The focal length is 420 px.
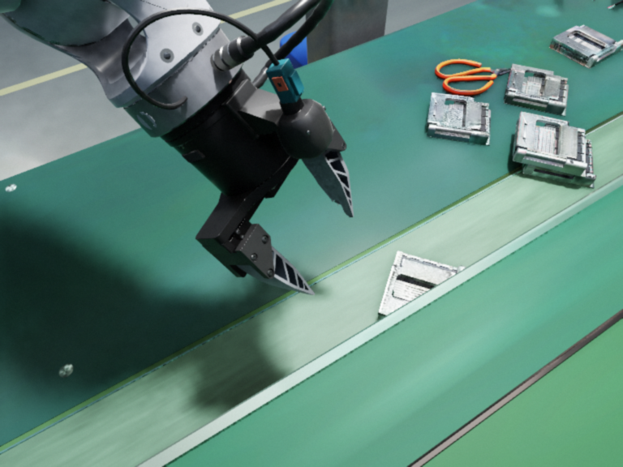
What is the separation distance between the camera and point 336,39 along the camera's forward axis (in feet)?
2.359

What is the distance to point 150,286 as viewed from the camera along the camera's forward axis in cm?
45.9

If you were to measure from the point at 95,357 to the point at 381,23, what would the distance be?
689 mm

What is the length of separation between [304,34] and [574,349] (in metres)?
0.303

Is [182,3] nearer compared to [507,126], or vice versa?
[182,3]

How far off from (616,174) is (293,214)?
16.28 inches

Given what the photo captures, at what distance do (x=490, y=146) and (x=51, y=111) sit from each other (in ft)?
6.286

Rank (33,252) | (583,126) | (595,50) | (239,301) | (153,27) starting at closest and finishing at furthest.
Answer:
(153,27) < (239,301) < (33,252) < (583,126) < (595,50)

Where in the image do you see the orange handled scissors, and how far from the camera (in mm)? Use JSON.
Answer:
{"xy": [457, 79], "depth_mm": 638}

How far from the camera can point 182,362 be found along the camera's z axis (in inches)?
16.20

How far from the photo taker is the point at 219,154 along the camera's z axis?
0.256 meters

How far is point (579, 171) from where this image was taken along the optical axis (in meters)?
0.501

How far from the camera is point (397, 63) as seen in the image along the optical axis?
2.218 ft

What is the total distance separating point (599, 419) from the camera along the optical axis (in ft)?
0.954

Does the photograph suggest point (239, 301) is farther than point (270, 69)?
Yes

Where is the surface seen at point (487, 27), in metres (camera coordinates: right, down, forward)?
(0.306, -0.358, 0.726)

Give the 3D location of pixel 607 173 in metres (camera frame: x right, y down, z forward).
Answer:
(0.378, -0.077, 0.533)

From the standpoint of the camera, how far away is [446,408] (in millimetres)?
298
